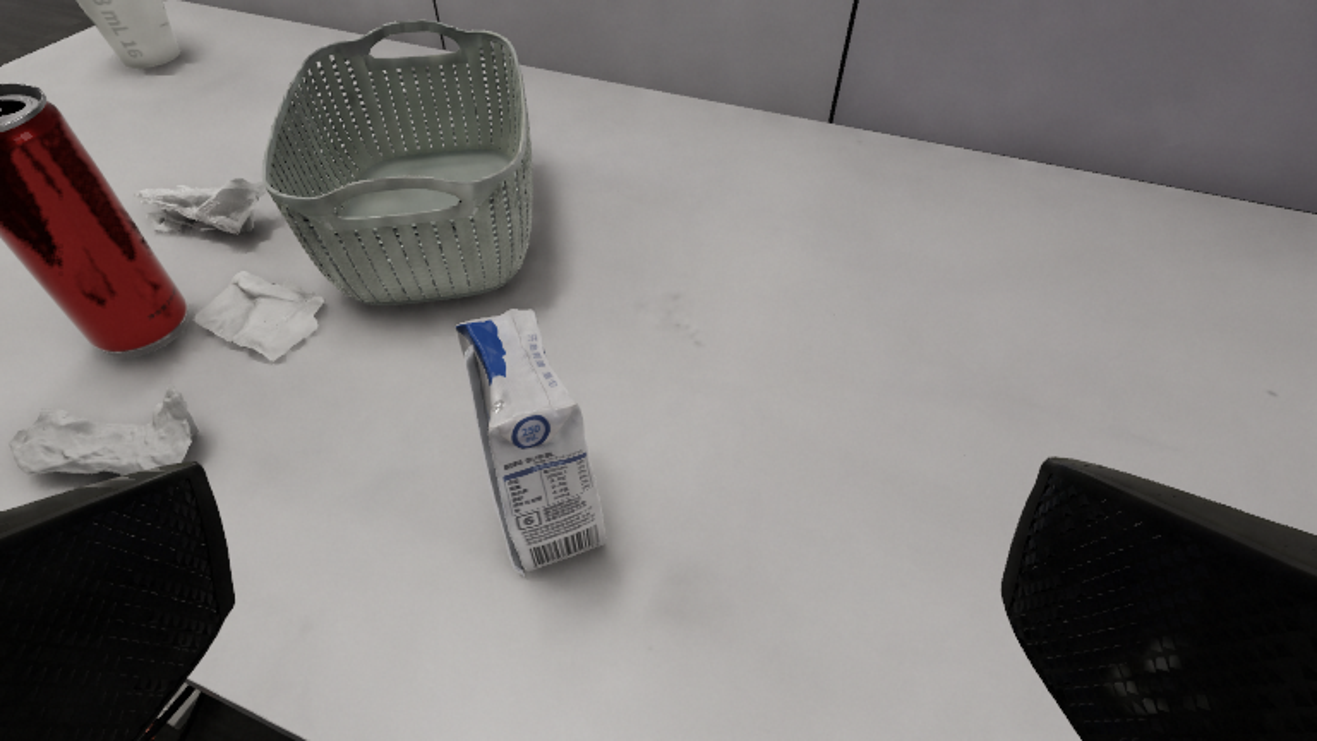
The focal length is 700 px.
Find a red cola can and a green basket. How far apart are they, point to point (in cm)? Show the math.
Red cola can: pixel (47, 172), depth ≈ 35.0 cm
Green basket: pixel (451, 234), depth ≈ 41.4 cm
Difference across the image ≈ 18.3 cm
Depth difference = 41.4 - 35.0 = 6.4 cm
Distance = √(difference across the image² + depth difference²) = √(18.3² + 6.4²) = 19.4 cm
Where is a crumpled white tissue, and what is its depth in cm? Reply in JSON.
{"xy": [216, 204], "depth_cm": 49.0}
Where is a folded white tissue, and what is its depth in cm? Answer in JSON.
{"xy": [254, 326], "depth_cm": 43.8}
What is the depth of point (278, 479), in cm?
37.1
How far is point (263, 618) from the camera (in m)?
0.32
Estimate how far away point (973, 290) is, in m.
0.47
